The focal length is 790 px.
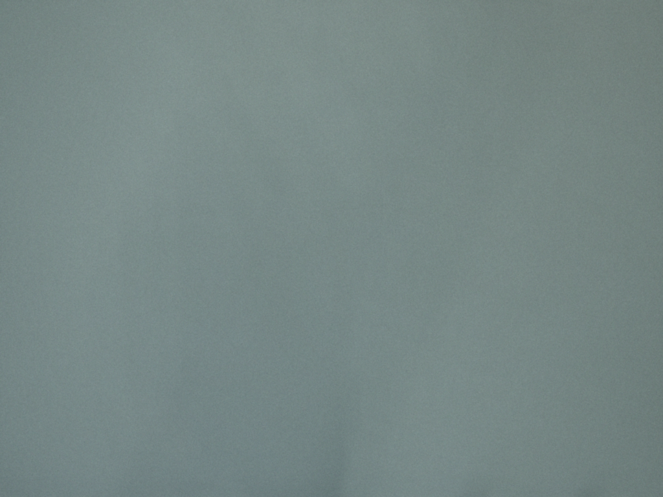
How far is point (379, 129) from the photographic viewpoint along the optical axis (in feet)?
0.380

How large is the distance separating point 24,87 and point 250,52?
0.109 ft

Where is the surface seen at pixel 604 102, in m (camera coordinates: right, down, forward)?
(0.040, -0.021, 0.116)

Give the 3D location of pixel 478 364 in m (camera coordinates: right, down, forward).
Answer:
(0.022, 0.018, 0.120)

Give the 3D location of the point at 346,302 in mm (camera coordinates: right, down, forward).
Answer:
(2, 8, 119)

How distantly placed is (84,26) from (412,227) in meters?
0.056

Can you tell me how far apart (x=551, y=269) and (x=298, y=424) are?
1.78 inches

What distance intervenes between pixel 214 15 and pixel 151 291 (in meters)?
0.042

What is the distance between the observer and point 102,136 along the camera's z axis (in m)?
0.115

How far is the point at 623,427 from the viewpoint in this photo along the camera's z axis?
0.122 m

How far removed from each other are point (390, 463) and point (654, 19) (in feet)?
0.252

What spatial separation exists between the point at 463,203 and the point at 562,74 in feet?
0.077

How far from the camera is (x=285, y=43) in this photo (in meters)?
0.114

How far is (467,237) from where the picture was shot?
118 millimetres

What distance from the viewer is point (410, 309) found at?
119 millimetres

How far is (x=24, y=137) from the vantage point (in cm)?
11.5

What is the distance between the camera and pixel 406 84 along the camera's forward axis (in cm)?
11.5

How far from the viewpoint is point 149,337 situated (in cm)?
11.9
